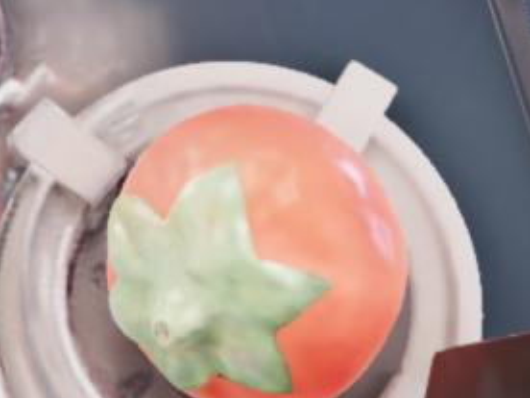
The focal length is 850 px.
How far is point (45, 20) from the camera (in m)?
0.15
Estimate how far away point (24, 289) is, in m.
0.13
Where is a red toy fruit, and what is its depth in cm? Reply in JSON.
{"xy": [212, 258], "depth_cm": 9.9}
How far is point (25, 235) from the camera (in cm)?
13.3
